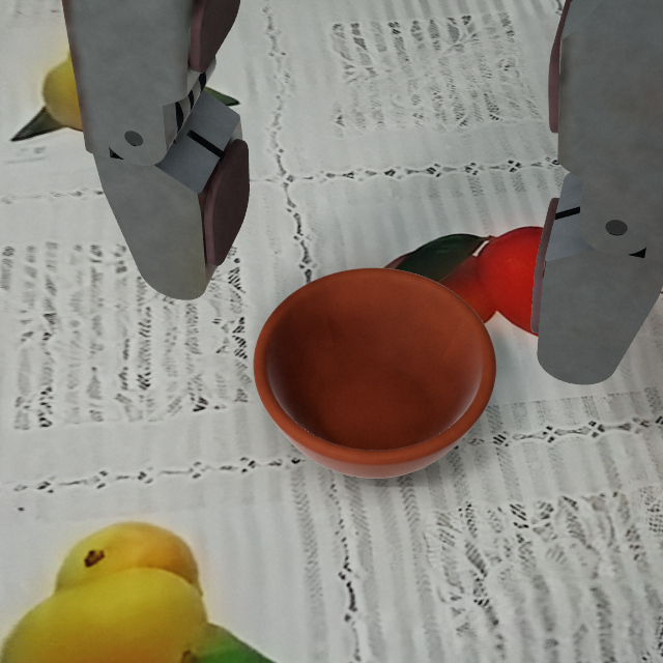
[request] Estimate the distance between the camera and the small reddish-brown bowl seen at (373, 385). Answer in cm.
[reply] Estimated at 37.9 cm.
[request] Estimate the distance between the camera and the surface at (660, 29). Answer in cm.
[reply] Estimated at 22.1 cm.
[request] Estimate the distance between the camera and the surface at (591, 143). Answer in cm.
[reply] Estimated at 24.6 cm.
[request] Estimate the distance between the camera and the surface at (497, 268). Answer in cm.
[reply] Estimated at 41.5 cm.
